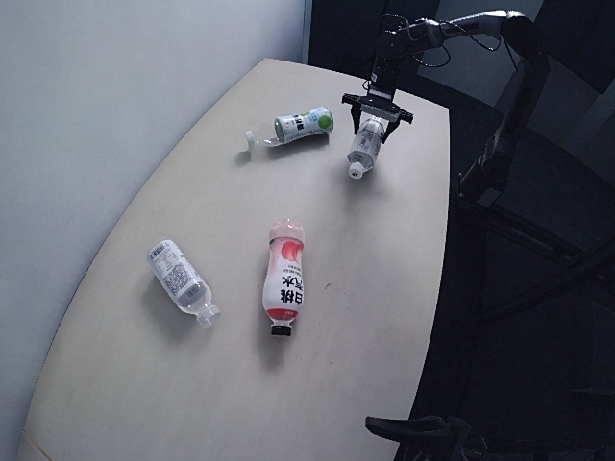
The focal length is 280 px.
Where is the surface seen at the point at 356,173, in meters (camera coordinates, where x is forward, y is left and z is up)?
(0.558, -0.102, 0.118)

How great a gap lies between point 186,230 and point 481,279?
2.228 feet

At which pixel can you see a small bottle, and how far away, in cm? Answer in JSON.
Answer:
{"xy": [161, 264], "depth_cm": 43.2}

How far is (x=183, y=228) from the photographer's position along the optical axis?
0.539 m

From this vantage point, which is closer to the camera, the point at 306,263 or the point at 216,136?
the point at 306,263

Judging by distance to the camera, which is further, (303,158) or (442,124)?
(442,124)

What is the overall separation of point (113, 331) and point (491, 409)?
0.765 meters

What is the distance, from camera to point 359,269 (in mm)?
519

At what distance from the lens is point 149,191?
0.580 m

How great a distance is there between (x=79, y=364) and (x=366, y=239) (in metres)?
0.650

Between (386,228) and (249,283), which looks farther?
(386,228)

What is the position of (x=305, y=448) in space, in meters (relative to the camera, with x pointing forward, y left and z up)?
(0.356, 0.004, -0.354)

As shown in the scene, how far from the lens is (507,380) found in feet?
1.378

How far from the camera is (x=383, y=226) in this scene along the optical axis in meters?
0.569

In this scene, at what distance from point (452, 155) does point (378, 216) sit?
1601mm

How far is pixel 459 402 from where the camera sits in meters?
0.432

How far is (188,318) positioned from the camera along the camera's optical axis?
45.1 centimetres

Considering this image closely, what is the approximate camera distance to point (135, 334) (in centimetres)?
42.4
